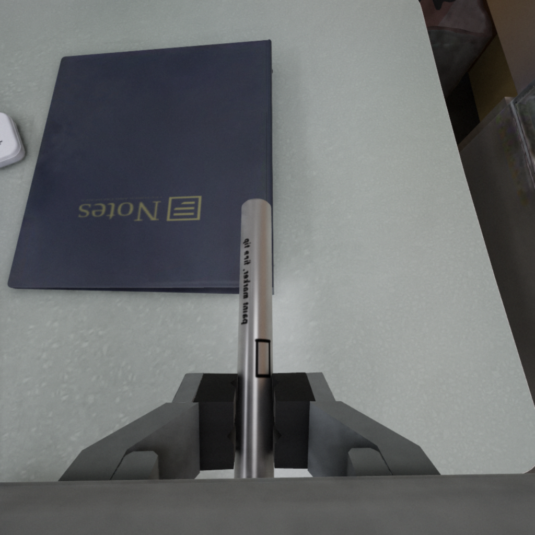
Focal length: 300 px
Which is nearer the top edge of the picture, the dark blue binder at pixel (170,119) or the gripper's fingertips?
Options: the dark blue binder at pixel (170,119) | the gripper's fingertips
the dark blue binder at pixel (170,119)
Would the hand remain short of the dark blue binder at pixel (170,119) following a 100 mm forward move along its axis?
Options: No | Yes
Yes
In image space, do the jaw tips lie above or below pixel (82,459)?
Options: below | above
above
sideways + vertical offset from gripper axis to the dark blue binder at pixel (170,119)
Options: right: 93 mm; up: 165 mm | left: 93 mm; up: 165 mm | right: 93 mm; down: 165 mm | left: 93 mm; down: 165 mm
left: 93 mm; up: 165 mm
